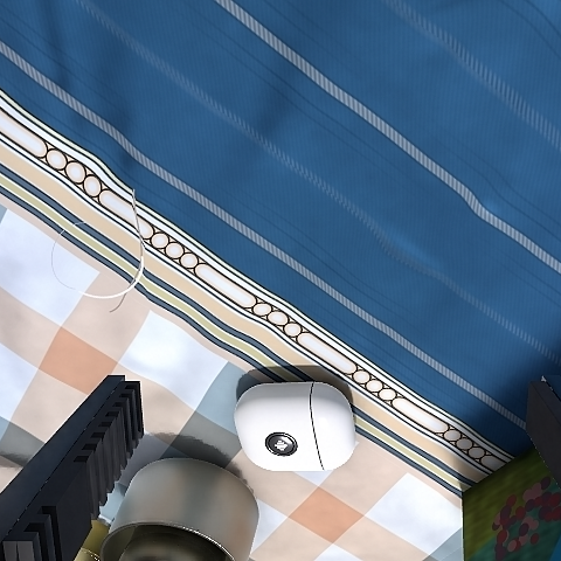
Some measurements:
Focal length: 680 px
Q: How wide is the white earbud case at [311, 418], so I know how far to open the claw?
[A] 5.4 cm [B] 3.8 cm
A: [A] 5.4 cm
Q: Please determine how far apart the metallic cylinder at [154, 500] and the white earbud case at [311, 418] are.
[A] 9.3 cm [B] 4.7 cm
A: [A] 9.3 cm
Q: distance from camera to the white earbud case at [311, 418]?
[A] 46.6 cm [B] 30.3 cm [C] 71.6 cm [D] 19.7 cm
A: [B] 30.3 cm
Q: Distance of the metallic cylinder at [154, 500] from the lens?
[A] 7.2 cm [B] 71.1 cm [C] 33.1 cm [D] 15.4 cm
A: [C] 33.1 cm
